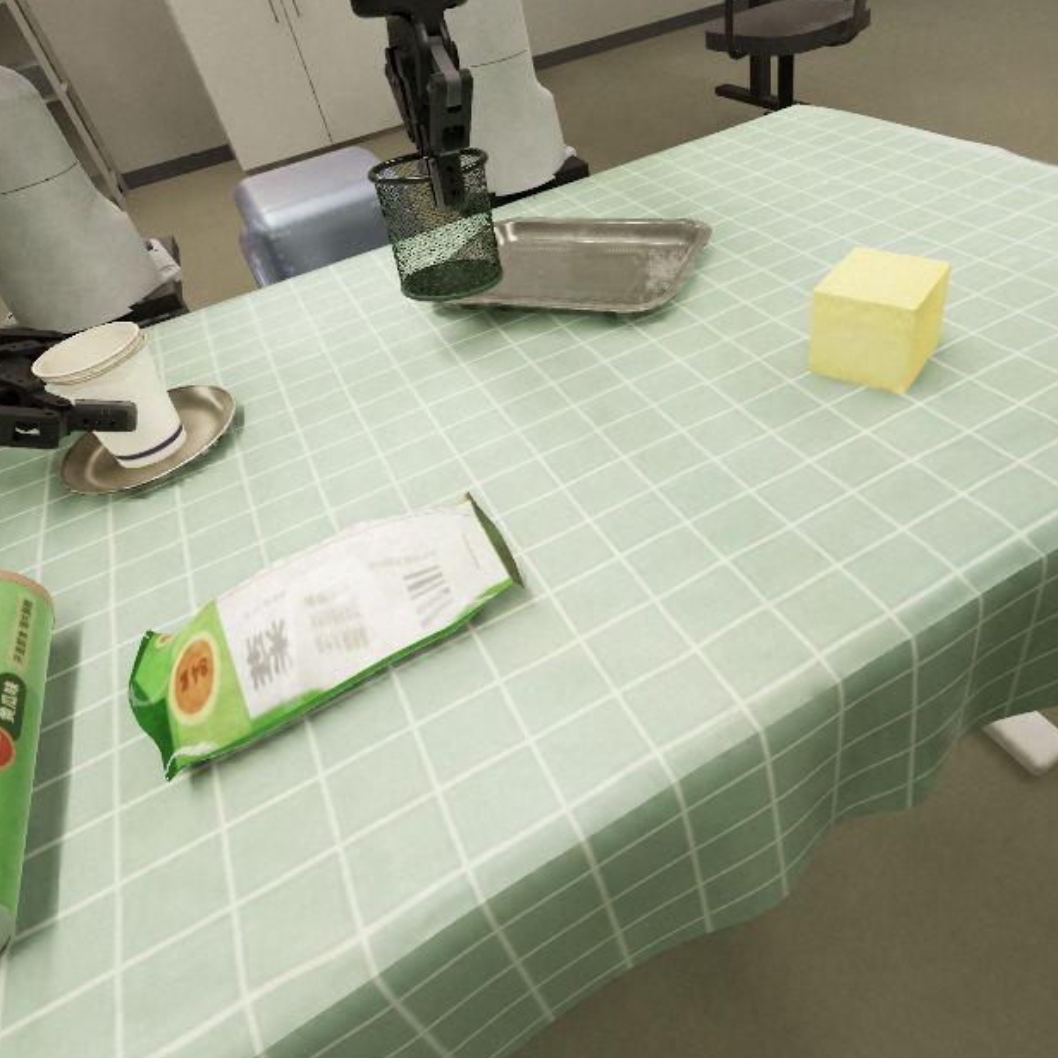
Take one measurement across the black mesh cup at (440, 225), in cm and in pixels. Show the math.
Real size ≈ 8.1 cm
Opposite edges: (387, 233), (491, 218)
Size in the image = √((491 - 387)² + (233 - 218)²) = 105 px
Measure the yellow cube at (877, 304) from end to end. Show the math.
Real size ≈ 9.8 cm
Opposite edges: (862, 385), (887, 251)
Size in the image = √((887 - 862)² + (385 - 251)²) = 136 px
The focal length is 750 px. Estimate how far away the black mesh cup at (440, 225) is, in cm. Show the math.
Distance from the camera = focal length · real size / size in the image = 750 · 8.1 / 105 = 57.9 cm
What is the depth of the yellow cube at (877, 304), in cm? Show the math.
Distance from the camera = focal length · real size / size in the image = 750 · 9.8 / 136 = 54.0 cm
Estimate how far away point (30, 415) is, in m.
0.492
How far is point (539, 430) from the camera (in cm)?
55.5
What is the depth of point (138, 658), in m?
0.409
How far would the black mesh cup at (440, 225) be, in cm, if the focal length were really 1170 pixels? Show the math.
Distance from the camera = focal length · real size / size in the image = 1170 · 8.1 / 105 = 90.3 cm
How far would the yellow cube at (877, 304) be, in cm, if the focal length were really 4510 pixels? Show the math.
Distance from the camera = focal length · real size / size in the image = 4510 · 9.8 / 136 = 325.0 cm
